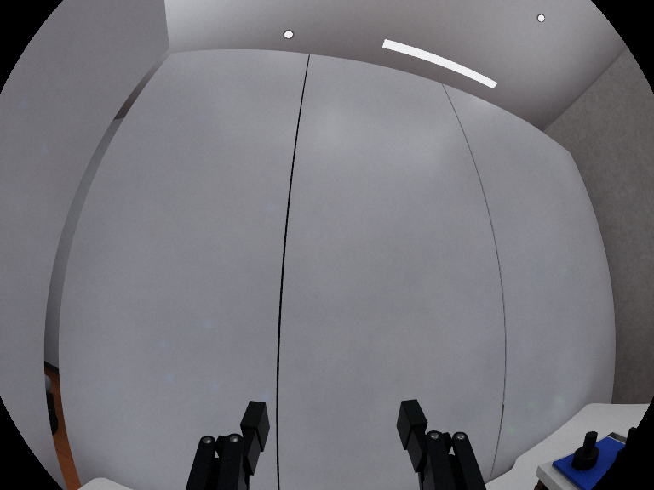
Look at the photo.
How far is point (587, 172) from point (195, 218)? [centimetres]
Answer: 142.2 cm
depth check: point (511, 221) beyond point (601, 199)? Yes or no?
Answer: no
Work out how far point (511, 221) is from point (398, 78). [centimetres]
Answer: 46.0 cm
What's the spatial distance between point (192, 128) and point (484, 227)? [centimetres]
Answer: 59.3 cm
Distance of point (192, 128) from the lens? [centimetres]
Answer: 38.6 cm
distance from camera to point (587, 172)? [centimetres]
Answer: 63.3 cm
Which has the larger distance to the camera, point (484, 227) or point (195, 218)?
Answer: point (484, 227)
